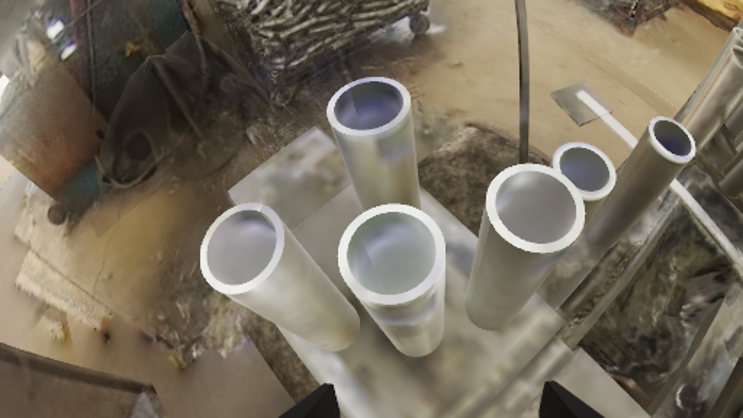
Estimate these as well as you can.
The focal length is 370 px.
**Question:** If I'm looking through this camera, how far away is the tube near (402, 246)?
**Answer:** 19.3 cm from the camera.

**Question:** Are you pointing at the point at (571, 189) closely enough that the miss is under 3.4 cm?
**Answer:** No.

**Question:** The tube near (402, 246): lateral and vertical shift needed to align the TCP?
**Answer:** You'd go 1.9 cm left and 0.9 cm up.

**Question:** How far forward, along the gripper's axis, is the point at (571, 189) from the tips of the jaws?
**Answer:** Roughly 8.3 cm ahead of the tips.

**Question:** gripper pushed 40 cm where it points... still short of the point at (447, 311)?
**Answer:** No.

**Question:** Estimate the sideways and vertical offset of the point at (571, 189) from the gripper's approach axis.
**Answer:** Aligning the claw with the point at (571, 189) in the tool frame takes 6.1 cm right and 4.4 cm up.

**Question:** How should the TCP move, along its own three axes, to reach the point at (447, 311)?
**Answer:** The gripper should go 0.9 cm right, 8.6 cm down and 19.0 cm forward.

